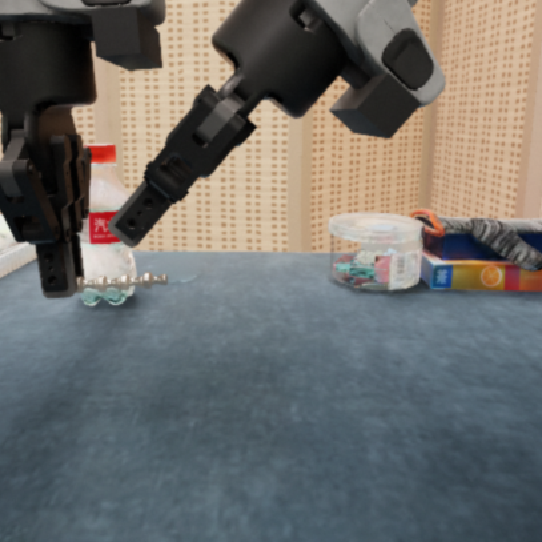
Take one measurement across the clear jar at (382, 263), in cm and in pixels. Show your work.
Real span: about 9.5 cm
Edge pixels: (330, 261), (420, 265)
Span in pixels = sqrt((420 - 330)^2 + (265 - 261)^2) = 90 px
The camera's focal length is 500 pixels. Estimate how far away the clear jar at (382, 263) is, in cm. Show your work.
Depth = focal length * real span / span in pixels = 500 * 9.5 / 90 = 52.8 cm
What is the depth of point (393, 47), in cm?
27.6
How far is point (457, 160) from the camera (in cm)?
134.9
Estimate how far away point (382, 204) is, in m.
1.42
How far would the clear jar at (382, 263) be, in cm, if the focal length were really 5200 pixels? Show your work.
Depth = focal length * real span / span in pixels = 5200 * 9.5 / 90 = 548.9 cm
